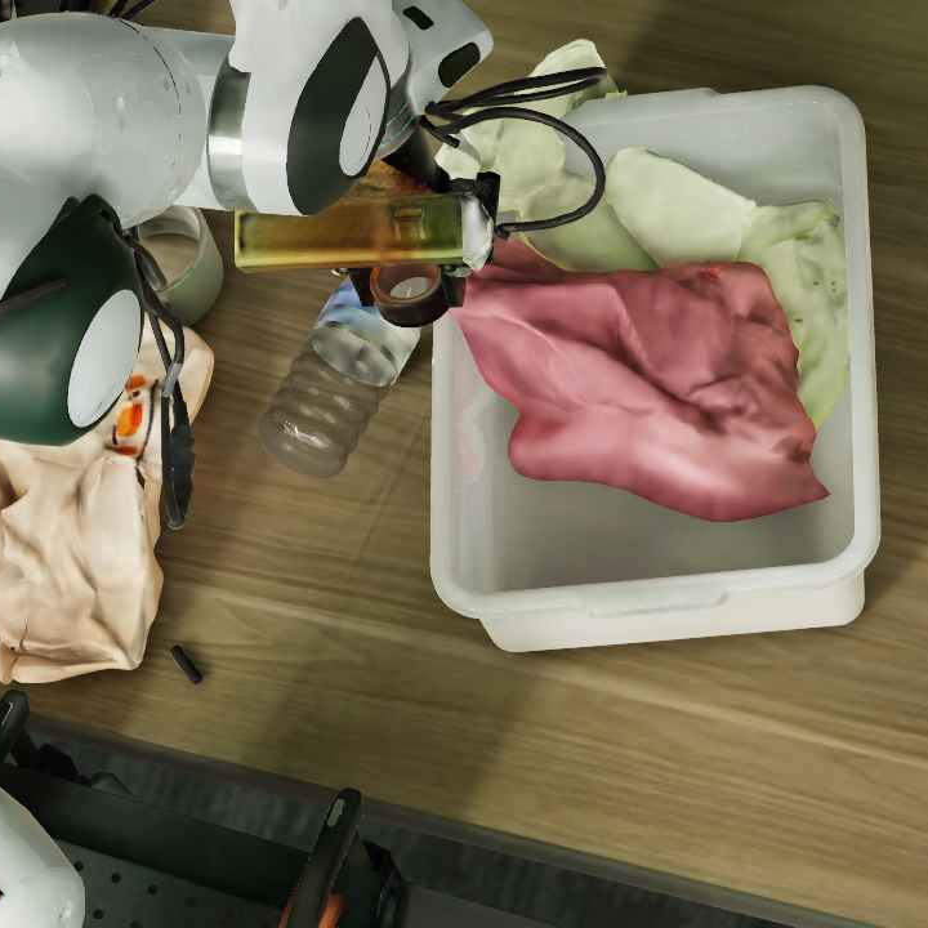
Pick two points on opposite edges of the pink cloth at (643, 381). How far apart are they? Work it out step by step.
Physical size: about 20.2 cm
Edge pixels: (475, 363), (800, 399)
Size in the image = sqrt((800 - 475)^2 + (399 - 363)^2) = 327 px
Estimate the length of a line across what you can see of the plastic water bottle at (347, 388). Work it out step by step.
Physical size: about 6.0 cm
Edge pixels: (295, 358), (378, 407)
Size in the image = sqrt((378 - 295)^2 + (407 - 358)^2) = 96 px
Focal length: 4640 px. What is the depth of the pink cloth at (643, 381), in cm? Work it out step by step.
Depth = focal length * physical size / size in the image = 4640 * 20.2 / 327 = 286.6 cm
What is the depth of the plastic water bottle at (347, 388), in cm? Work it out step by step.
Depth = focal length * physical size / size in the image = 4640 * 6.0 / 96 = 290.0 cm
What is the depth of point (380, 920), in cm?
270.9
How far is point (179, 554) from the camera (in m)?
2.903
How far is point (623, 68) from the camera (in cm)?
303.8
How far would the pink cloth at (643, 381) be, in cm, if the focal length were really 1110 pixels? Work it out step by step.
Depth = focal length * physical size / size in the image = 1110 * 20.2 / 327 = 68.6 cm
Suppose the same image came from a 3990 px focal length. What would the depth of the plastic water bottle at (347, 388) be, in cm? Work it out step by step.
Depth = focal length * physical size / size in the image = 3990 * 6.0 / 96 = 249.4 cm
